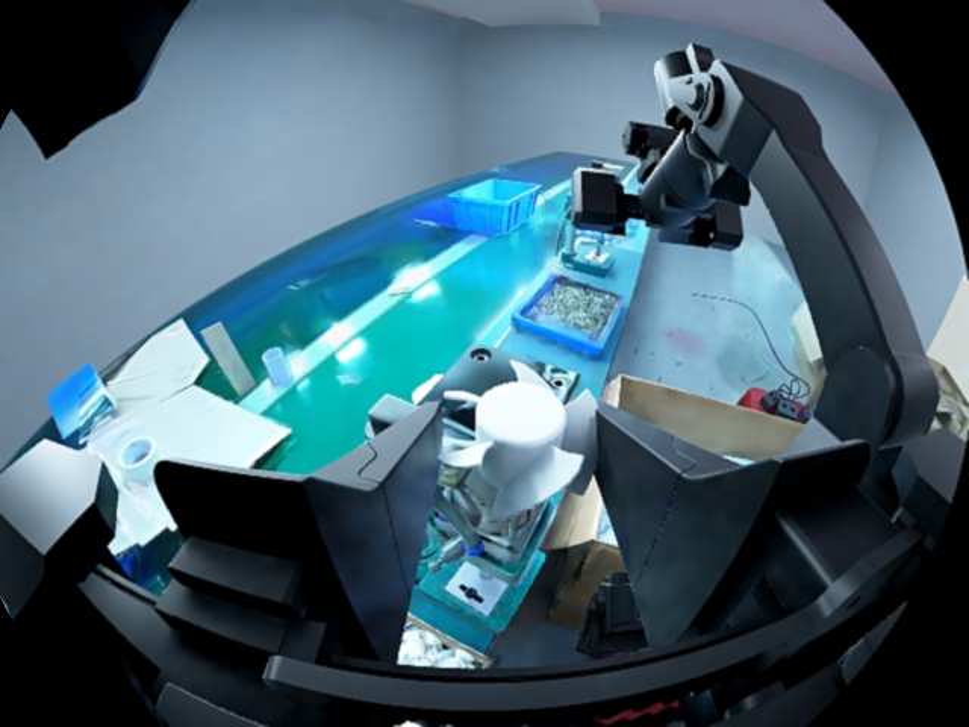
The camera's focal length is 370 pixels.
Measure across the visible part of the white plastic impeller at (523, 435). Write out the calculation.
Physical span ≈ 4.4 cm
Endpoints: (439, 461), (594, 414)
Span in pixels = √((594 - 439)² + (461 - 414)²) = 162 px
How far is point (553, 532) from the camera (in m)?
0.574
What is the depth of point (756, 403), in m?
1.074
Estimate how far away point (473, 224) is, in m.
1.488
